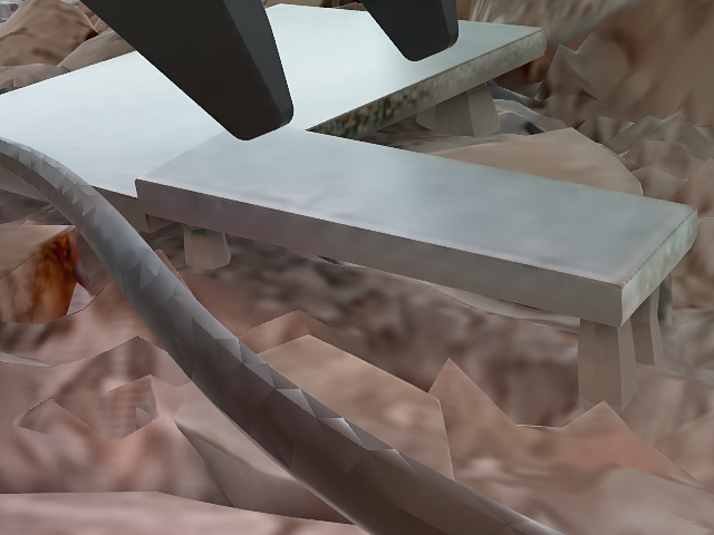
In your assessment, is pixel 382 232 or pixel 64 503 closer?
pixel 64 503

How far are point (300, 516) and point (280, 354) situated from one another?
3.4 cm

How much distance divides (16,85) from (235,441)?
0.623 feet

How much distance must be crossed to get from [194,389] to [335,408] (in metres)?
0.021

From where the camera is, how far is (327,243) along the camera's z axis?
196mm

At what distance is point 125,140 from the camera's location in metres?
0.255

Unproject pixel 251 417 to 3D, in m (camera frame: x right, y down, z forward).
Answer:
(-0.009, 0.014, 0.105)

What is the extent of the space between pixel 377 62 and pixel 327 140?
2.67 inches

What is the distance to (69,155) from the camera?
251mm

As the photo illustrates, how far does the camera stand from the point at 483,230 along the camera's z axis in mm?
187

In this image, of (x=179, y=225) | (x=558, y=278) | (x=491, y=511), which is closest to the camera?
(x=491, y=511)

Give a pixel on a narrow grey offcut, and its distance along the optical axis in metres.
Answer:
(521,230), 0.186 metres

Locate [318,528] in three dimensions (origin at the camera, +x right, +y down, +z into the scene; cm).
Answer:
(-0.5, 3.1, 13.8)

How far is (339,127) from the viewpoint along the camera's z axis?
0.833 feet

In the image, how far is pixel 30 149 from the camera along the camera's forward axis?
0.719 ft

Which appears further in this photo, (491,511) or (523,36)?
(523,36)

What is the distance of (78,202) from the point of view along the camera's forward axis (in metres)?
0.180

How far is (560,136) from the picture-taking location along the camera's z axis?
0.858 feet
